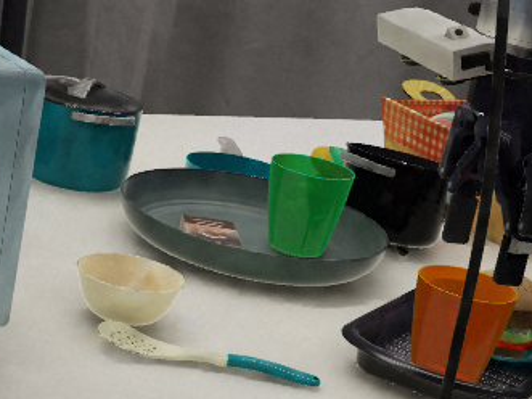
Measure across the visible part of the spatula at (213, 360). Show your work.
Physical size ~ 15.9 cm
Edges: (98, 330), (312, 386)
Apparent size = sqrt((312 - 98)**2 + (386 - 330)**2) = 221 px
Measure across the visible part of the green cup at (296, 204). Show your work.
Physical size ~ 6.7 cm
Edges: (268, 197), (340, 215)
Apparent size = sqrt((340 - 268)**2 + (215 - 197)**2) = 74 px
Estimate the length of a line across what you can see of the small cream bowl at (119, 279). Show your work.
Physical size ~ 7.3 cm
Edges: (78, 279), (176, 299)
Apparent size = sqrt((176 - 78)**2 + (299 - 279)**2) = 100 px
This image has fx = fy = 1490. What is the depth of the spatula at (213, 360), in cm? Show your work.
Depth = focal length * physical size / apparent size = 1490 * 15.9 / 221 = 107.2 cm
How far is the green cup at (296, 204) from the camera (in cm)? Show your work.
Depth = focal length * physical size / apparent size = 1490 * 6.7 / 74 = 134.9 cm
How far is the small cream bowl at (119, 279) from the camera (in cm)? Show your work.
Depth = focal length * physical size / apparent size = 1490 * 7.3 / 100 = 108.8 cm
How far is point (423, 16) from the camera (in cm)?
106.7
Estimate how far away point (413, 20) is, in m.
1.059
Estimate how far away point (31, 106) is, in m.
0.933
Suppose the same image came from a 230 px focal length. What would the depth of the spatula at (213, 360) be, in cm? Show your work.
Depth = focal length * physical size / apparent size = 230 * 15.9 / 221 = 16.5 cm
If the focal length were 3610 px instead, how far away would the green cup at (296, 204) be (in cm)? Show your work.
Depth = focal length * physical size / apparent size = 3610 * 6.7 / 74 = 326.9 cm
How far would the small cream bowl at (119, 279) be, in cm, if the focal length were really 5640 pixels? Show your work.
Depth = focal length * physical size / apparent size = 5640 * 7.3 / 100 = 411.7 cm
